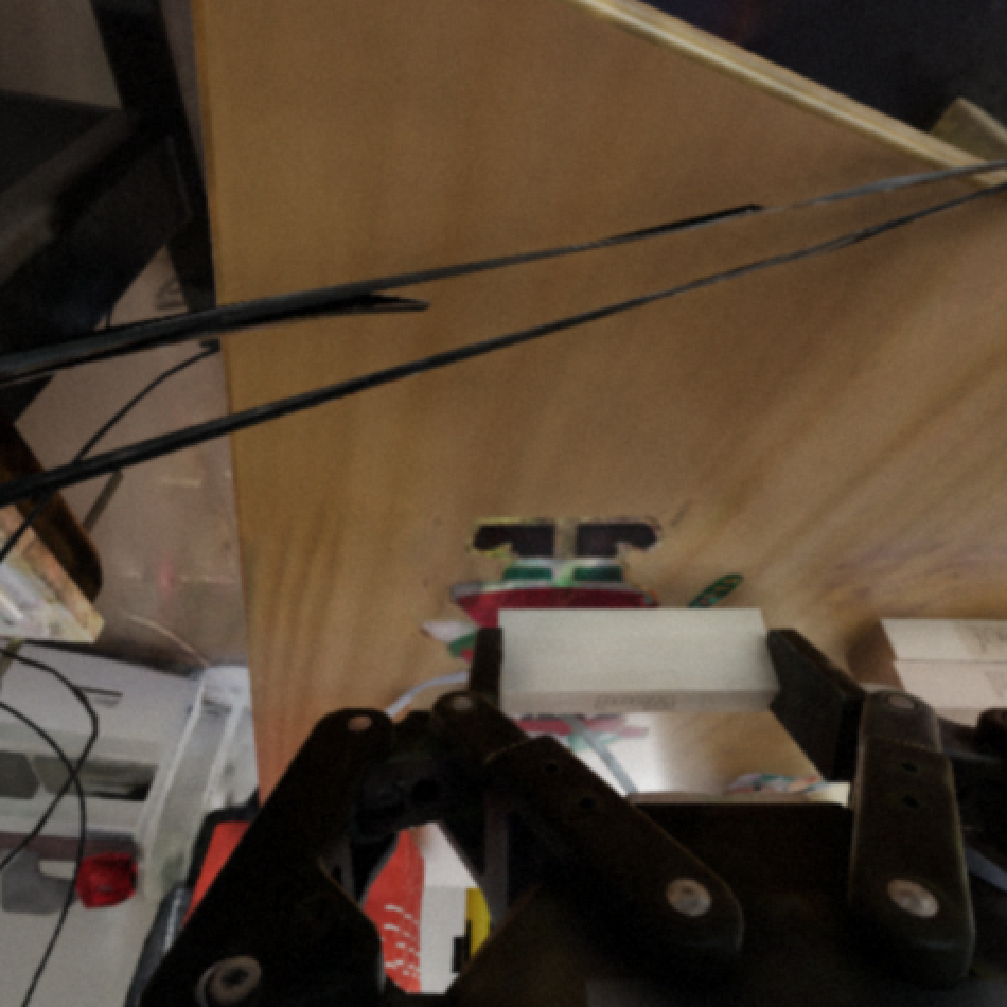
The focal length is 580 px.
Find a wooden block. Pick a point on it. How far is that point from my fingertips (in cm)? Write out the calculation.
Where the fingertips would meet: at (630, 650), depth ≈ 16.7 cm
Wooden block: at (732, 654), depth ≈ 15.7 cm
Forward = object depth - fingertip depth = 15.7 - 16.7 = -1.0 cm
Right of the fingertips ≈ 2.6 cm
Down from the fingertips ≈ 0.0 cm
Distance = sqrt(forward^2 + right^2 + down^2) = sqrt((-1.0)^2 + 2.6^2 + 0.0^2) = 2.8 cm
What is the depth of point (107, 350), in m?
0.047
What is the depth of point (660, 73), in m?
0.078
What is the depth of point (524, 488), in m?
0.139
